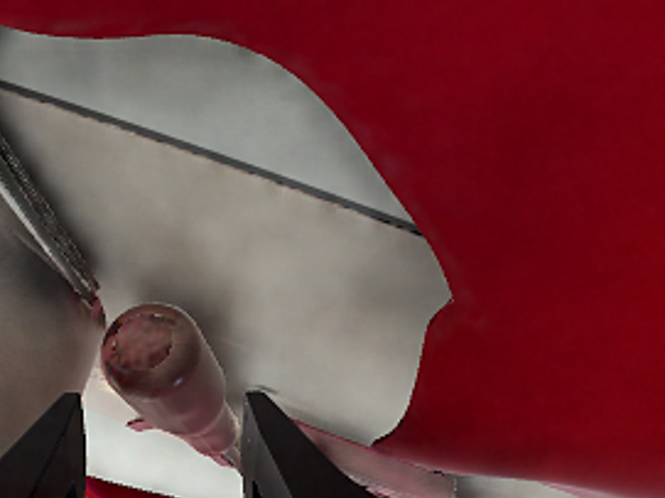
- Camera distance of point (568, 310), in meters?
- 0.081 meters
- What's the camera's distance to the reddish tool handle at (141, 349), in meters?
- 0.130 meters
- From the camera, how far is point (531, 163), in meters?
- 0.070 meters
- From where this photo was taken, how far away is point (592, 202), in meters?
- 0.071 meters
- Is point (361, 366) more in the foreground than point (614, 52)? (yes/no)
- No
- Let me know the depth of point (226, 25). Use meters.
- 0.063 meters
- What is the distance between the camera and point (533, 155), in meters?
- 0.069 meters
- How far from the reddish tool handle at (141, 349) is point (531, 163), in meters?
- 0.088 meters
